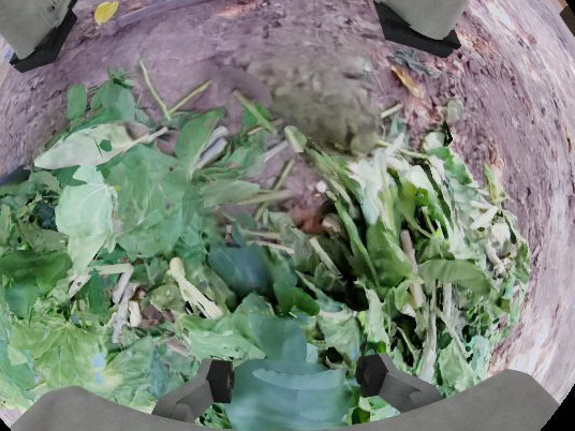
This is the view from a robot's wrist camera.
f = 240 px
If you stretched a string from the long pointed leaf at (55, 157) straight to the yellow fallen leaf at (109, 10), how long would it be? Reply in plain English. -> It comes to 15.4 inches.
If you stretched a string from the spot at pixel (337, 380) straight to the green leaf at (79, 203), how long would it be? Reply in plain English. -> It comes to 12.5 inches.
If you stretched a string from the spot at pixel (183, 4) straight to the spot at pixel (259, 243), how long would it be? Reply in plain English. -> It comes to 18.1 inches.
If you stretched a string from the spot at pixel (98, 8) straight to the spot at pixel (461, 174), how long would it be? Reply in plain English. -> It comes to 31.7 inches.
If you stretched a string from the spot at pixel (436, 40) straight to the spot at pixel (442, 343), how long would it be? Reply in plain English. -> It comes to 19.0 inches.
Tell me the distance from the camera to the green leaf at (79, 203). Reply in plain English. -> 8.7 inches or so.
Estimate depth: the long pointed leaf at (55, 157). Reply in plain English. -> About 8.6 inches.
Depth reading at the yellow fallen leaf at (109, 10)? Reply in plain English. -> 11.4 inches from the camera.
